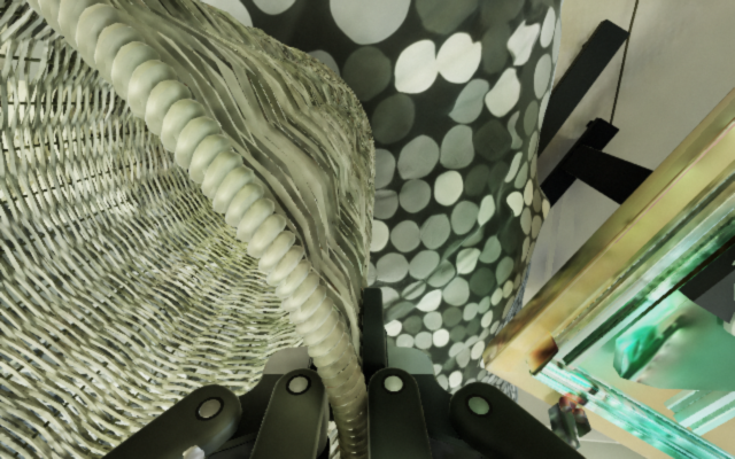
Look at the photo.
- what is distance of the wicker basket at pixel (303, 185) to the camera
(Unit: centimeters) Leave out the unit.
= 7.7
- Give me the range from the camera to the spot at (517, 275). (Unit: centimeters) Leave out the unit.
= 53.1
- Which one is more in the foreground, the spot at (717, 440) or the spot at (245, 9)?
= spot at (245, 9)
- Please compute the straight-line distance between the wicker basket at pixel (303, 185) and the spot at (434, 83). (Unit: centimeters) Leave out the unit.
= 32.1
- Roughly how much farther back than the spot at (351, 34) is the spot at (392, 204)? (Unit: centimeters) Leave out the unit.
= 7.1
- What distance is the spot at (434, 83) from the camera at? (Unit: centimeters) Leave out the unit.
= 34.9
